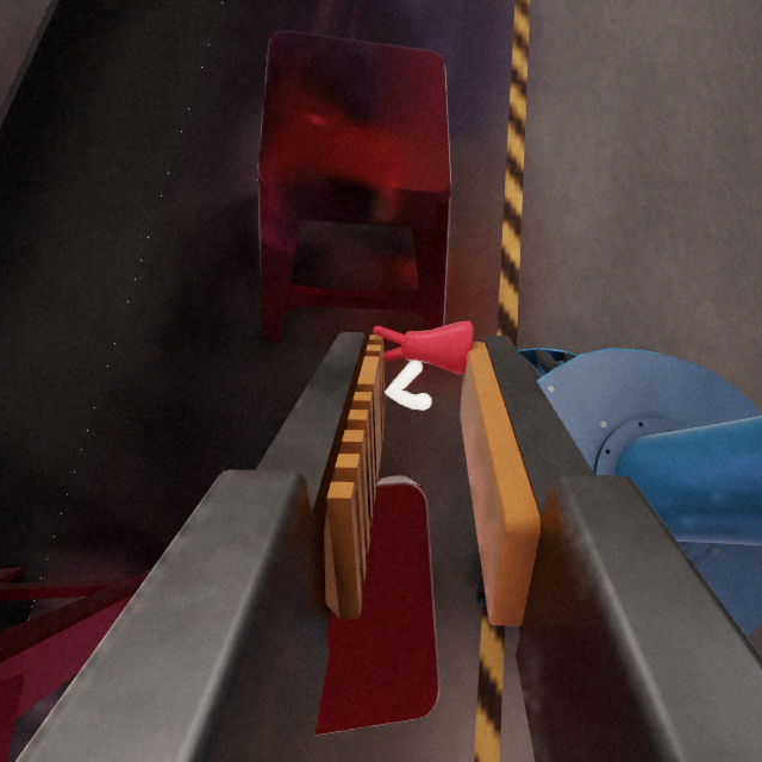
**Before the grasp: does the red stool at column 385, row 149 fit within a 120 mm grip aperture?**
no

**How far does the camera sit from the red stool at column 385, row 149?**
66 cm

